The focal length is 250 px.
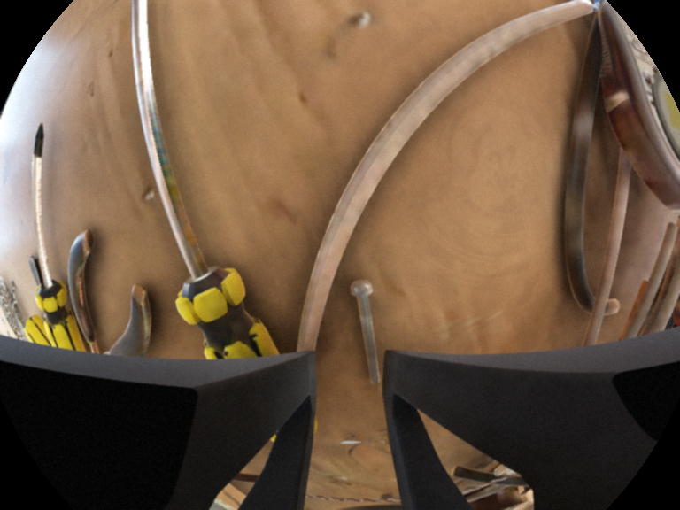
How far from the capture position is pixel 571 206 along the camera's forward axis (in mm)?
55

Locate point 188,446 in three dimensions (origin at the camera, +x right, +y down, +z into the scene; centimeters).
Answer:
(-0.9, 1.2, 1.0)

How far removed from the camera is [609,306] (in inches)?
2.59

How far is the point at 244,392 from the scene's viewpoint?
2.0cm

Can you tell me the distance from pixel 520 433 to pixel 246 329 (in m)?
0.062

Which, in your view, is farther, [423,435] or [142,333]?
[142,333]

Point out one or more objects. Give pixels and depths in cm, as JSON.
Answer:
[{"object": "long bolt", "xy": [365, 285], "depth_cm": 6.5}, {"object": "yellow screwdriver", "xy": [224, 336], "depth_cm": 5.7}, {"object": "pliers", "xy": [82, 315], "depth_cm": 6.9}]

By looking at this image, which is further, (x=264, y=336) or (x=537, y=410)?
(x=264, y=336)

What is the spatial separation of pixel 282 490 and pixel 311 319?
1.68 inches

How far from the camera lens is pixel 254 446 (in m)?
0.020

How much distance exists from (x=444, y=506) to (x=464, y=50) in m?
0.090

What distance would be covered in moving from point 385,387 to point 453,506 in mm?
38

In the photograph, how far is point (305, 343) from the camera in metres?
0.068

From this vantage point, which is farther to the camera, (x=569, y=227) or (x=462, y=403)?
(x=569, y=227)

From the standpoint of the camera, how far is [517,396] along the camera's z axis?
0.049ft

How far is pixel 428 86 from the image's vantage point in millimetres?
40

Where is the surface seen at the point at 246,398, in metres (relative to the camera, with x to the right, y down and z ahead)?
(-0.009, 0.013, 0.020)

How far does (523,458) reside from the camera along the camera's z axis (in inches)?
0.47
